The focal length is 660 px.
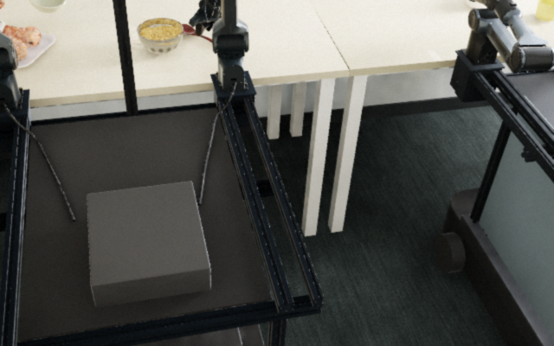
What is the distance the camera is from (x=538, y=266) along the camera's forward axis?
192.2 centimetres

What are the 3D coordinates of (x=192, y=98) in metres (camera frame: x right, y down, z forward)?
(-0.353, -0.313, 2.773)

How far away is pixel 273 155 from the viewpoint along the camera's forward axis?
284.1 cm

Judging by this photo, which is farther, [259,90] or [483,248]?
[259,90]

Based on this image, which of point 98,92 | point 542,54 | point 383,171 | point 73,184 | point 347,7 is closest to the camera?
point 73,184

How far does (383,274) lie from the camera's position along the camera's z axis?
2.371 meters

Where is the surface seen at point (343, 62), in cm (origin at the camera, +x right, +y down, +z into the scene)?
(20.1, -33.6, 201.6)

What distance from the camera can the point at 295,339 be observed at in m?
2.149

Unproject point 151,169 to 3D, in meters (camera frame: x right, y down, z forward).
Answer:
(-0.305, -0.007, 1.616)

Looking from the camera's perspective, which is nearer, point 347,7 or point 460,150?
point 347,7

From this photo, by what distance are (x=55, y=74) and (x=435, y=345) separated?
144.9 centimetres

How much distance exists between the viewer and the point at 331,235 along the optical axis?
2.502 meters

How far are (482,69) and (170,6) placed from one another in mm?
1035

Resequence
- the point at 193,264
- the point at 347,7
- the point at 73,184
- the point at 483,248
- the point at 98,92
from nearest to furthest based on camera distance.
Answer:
the point at 193,264 < the point at 73,184 < the point at 98,92 < the point at 483,248 < the point at 347,7

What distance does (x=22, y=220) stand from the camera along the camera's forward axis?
146.6 centimetres

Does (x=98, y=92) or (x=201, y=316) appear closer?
(x=201, y=316)

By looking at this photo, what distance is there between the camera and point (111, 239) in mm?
1348

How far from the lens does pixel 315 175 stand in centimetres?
229.0

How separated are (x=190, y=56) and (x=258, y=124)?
0.401 metres

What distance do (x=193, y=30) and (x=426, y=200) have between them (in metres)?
1.182

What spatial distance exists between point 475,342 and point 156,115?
1.270 metres

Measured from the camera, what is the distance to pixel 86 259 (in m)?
1.394

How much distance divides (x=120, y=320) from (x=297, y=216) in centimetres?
134.6
